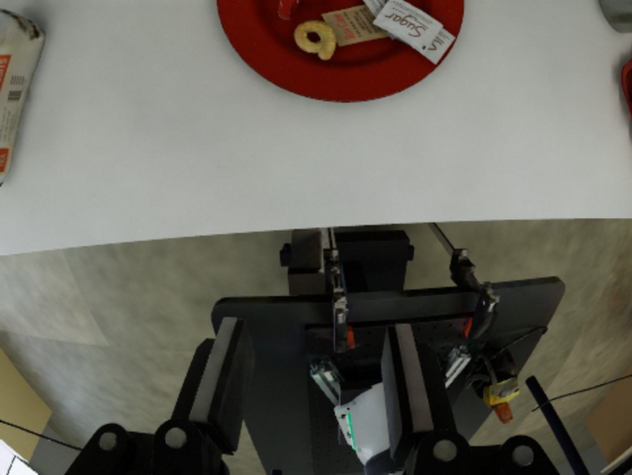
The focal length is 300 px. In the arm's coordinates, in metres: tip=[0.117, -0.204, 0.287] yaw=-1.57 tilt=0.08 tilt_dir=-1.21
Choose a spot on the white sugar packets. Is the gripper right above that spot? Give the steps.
White sugar packets: pixel (396, 17)
Going straight down, the gripper lands at: (312, 162)
Offset right in the picture ~ 0.086 m
Offset up in the picture ~ 0.162 m
Picture right, in the arm's axes = (cos(yaw), sin(yaw)) = (cos(-1.57), sin(-1.57)) = (0.001, -1.000)
Picture up, in the arm's axes = (-sin(yaw), cos(yaw)) = (1.000, 0.001)
Move = offset right * picture right + offset up * picture up = 0.086 * (0.001, -1.000) + 0.162 * (1.000, 0.001) = (0.162, -0.086) m
New position = tip + move = (0.117, -0.204) + (0.162, -0.086) = (0.279, -0.290) m
Distance to move = sqrt(0.162**2 + (-0.086)**2) = 0.183 m
Lined up (within 0.02 m)? 0.183 >= 0.02, so no
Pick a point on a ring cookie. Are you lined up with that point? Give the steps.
Ring cookie: pixel (326, 42)
Going straight down, the gripper lands at: (312, 162)
Offset right in the picture ~ 0.016 m
Offset up in the picture ~ 0.131 m
Picture right, in the arm's axes = (cos(yaw), sin(yaw)) = (cos(-1.57), sin(-1.57)) = (0.001, -1.000)
Picture up, in the arm's axes = (-sin(yaw), cos(yaw)) = (1.000, 0.001)
Move = offset right * picture right + offset up * picture up = 0.016 * (0.001, -1.000) + 0.131 * (1.000, 0.001) = (0.131, -0.016) m
New position = tip + move = (0.117, -0.204) + (0.131, -0.016) = (0.248, -0.220) m
Distance to move = sqrt(0.131**2 + (-0.016)**2) = 0.132 m
Lined up (within 0.02 m)? 0.132 >= 0.02, so no
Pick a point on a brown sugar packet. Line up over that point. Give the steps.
Brown sugar packet: pixel (359, 24)
Going straight down, the gripper lands at: (312, 162)
Offset right in the picture ~ 0.051 m
Offset up in the picture ~ 0.156 m
Picture right, in the arm's axes = (cos(yaw), sin(yaw)) = (cos(-1.57), sin(-1.57)) = (0.001, -1.000)
Picture up, in the arm's axes = (-sin(yaw), cos(yaw)) = (1.000, 0.001)
Move = offset right * picture right + offset up * picture up = 0.051 * (0.001, -1.000) + 0.156 * (1.000, 0.001) = (0.156, -0.051) m
New position = tip + move = (0.117, -0.204) + (0.156, -0.051) = (0.273, -0.255) m
Distance to move = sqrt(0.156**2 + (-0.051)**2) = 0.164 m
Lined up to begin with (within 0.02 m)? 0.164 >= 0.02, so no
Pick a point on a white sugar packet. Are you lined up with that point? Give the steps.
White sugar packet: pixel (438, 42)
Going straight down, the gripper lands at: (312, 162)
Offset right in the picture ~ 0.131 m
Offset up in the picture ~ 0.140 m
Picture right, in the arm's axes = (cos(yaw), sin(yaw)) = (cos(-1.57), sin(-1.57)) = (0.001, -1.000)
Picture up, in the arm's axes = (-sin(yaw), cos(yaw)) = (1.000, 0.001)
Move = offset right * picture right + offset up * picture up = 0.131 * (0.001, -1.000) + 0.140 * (1.000, 0.001) = (0.140, -0.131) m
New position = tip + move = (0.117, -0.204) + (0.140, -0.131) = (0.257, -0.335) m
Distance to move = sqrt(0.140**2 + (-0.131)**2) = 0.192 m
Lined up (within 0.02 m)? 0.192 >= 0.02, so no
